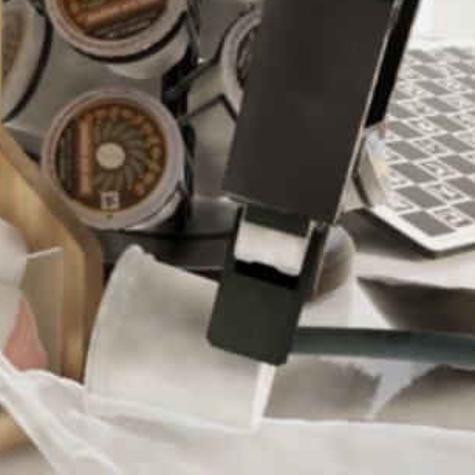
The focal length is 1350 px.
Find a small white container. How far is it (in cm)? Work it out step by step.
Location: (200, 378)
Edge pixels: (169, 409), (202, 276)
Apparent size = √((202 - 169)² + (409 - 276)²) = 137 px
True size ≈ 3.7 cm
Depth = focal length · true size / apparent size = 1350 · 3.7 / 137 = 36.5 cm
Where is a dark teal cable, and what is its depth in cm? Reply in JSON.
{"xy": [324, 342], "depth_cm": 39.8}
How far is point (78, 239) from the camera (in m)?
0.372
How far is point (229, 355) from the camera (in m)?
0.352
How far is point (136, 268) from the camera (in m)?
0.365
